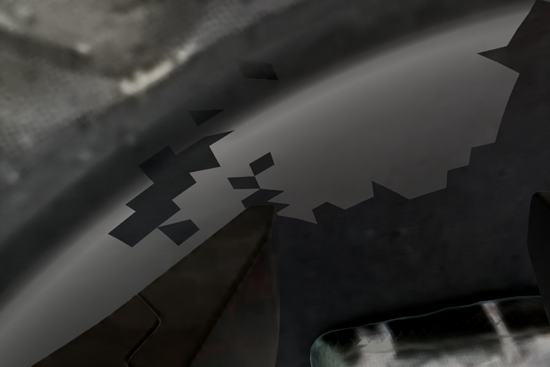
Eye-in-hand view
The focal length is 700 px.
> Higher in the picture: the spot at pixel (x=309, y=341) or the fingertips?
the fingertips
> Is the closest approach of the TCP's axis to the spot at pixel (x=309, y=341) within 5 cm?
no
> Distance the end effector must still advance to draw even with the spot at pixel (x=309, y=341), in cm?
about 10.0 cm
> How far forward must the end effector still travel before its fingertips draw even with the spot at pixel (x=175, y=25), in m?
about 0.037 m
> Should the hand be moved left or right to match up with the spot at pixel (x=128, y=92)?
left
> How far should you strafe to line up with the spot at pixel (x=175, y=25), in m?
left: 0.041 m
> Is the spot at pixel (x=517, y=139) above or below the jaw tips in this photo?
above
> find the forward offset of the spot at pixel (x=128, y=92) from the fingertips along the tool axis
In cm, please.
about 3.0 cm
